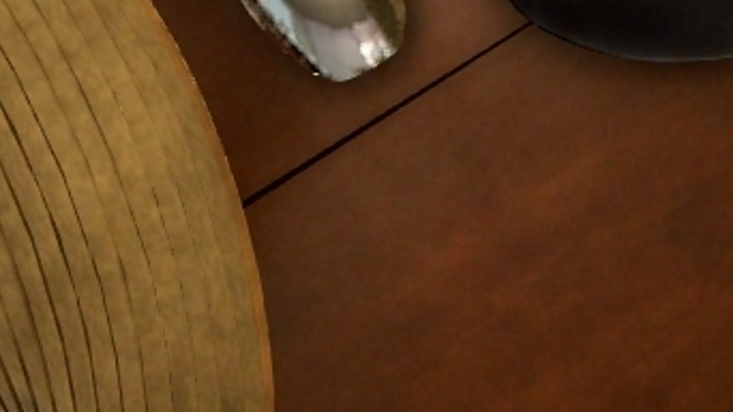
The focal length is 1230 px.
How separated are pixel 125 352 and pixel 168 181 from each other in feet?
0.093

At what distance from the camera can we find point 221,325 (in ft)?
0.685

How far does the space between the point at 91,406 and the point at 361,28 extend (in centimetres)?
13.7

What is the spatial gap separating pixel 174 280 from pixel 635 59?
16.5 cm

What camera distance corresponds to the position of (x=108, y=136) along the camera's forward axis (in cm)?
20.3

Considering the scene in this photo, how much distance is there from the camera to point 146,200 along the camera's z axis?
204 millimetres

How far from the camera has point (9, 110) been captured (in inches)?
7.96

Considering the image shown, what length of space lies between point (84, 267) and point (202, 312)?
20mm

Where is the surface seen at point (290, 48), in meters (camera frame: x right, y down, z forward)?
(-0.019, -0.039, 0.306)

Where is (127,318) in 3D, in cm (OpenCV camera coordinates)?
(-3.9, 1.8, 20.4)

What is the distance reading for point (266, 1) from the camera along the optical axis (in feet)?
1.013

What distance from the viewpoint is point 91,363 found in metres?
0.205

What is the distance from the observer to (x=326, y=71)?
30.6cm

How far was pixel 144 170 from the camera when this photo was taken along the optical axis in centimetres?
20.4

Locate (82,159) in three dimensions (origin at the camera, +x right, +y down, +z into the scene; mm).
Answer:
(-46, -8, 202)

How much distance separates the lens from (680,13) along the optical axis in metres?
0.296
